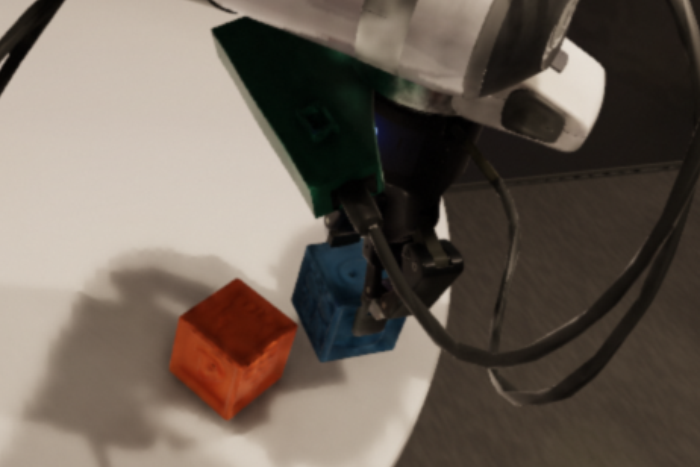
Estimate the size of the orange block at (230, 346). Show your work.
Physical size ≈ 7.4 cm
Endpoints: (192, 390), (269, 302)
Size in the image = √((269 - 192)² + (390 - 302)²) = 117 px
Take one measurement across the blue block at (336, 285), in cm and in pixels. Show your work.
Physical size ≈ 8.0 cm
Endpoints: (317, 244), (369, 354)
Size in the image = √((369 - 317)² + (354 - 244)²) = 122 px
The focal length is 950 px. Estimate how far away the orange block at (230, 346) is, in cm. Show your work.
Depth = focal length · physical size / size in the image = 950 · 7.4 / 117 = 60.1 cm
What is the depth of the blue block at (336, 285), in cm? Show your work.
Depth = focal length · physical size / size in the image = 950 · 8.0 / 122 = 62.3 cm
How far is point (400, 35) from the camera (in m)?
0.347
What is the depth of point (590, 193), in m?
2.194
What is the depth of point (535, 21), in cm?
33.9
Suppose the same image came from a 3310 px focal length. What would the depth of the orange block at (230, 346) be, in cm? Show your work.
Depth = focal length · physical size / size in the image = 3310 · 7.4 / 117 = 209.4 cm
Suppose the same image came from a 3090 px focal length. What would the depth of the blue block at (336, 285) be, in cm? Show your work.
Depth = focal length · physical size / size in the image = 3090 · 8.0 / 122 = 202.6 cm
